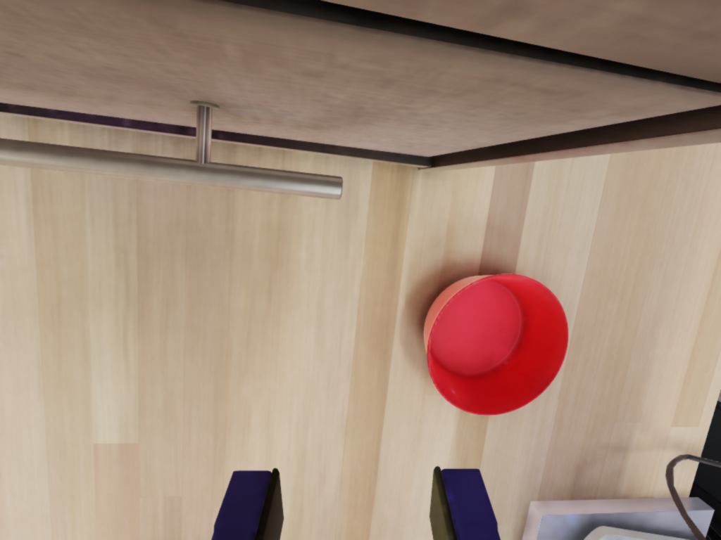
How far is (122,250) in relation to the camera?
0.298 meters

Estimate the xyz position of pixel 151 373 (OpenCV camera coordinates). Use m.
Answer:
(-0.169, 0.083, 0.320)

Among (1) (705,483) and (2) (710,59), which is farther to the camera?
(1) (705,483)

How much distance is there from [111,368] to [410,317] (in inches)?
9.66

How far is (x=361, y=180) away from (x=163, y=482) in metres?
0.307

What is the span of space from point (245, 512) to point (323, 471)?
30.0 centimetres

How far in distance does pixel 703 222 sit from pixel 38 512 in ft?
2.095

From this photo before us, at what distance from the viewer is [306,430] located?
0.352 m

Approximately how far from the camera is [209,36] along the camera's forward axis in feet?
0.256

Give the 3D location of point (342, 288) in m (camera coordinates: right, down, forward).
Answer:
(-0.015, 0.016, 0.330)

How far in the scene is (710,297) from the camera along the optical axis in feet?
1.281

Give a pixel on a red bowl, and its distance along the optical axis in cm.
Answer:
(500, 331), 35.9 cm

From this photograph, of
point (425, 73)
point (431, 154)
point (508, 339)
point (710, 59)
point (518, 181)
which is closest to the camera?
point (710, 59)

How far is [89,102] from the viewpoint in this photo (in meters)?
0.188

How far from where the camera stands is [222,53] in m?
0.089

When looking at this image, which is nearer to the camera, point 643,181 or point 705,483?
point 643,181

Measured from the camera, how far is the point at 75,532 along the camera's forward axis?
1.109 ft

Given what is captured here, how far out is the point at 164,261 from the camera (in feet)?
0.997
